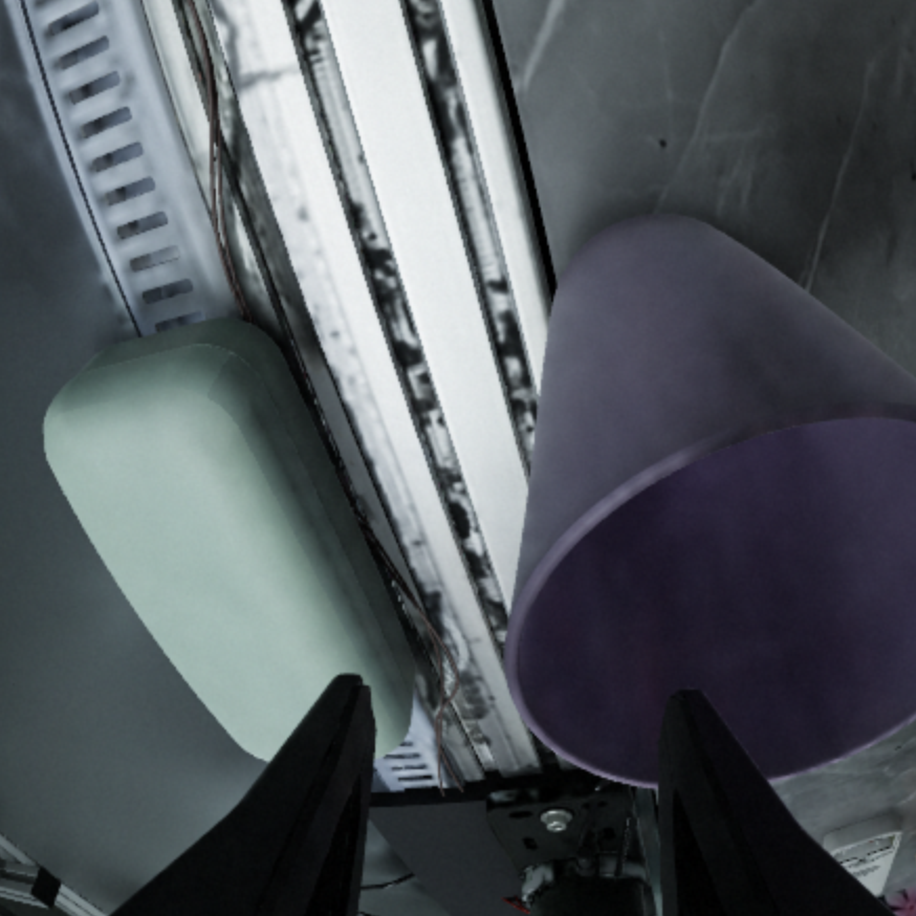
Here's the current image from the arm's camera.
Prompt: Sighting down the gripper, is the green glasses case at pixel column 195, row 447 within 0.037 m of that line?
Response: no

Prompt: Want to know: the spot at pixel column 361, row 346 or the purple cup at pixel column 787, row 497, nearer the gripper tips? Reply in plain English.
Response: The purple cup at pixel column 787, row 497 sits closer.

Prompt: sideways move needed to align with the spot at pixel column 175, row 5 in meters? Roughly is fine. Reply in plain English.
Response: Approximately 0.10 m to the left.

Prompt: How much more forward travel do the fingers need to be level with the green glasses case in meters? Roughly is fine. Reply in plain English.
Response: Around 0.08 m to go.

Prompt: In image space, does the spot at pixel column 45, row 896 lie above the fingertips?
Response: No.

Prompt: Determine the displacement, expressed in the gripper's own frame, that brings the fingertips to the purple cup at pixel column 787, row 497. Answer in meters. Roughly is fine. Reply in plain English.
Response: The gripper should go 0.06 m to the right, 0.02 m down and 0.08 m forward.

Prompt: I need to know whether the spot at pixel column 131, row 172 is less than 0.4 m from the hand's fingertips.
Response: yes

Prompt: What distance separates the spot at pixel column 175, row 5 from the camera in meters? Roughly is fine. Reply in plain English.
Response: About 0.17 m.

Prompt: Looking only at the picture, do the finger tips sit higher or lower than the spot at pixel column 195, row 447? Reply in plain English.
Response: The finger tips are lower in the picture.

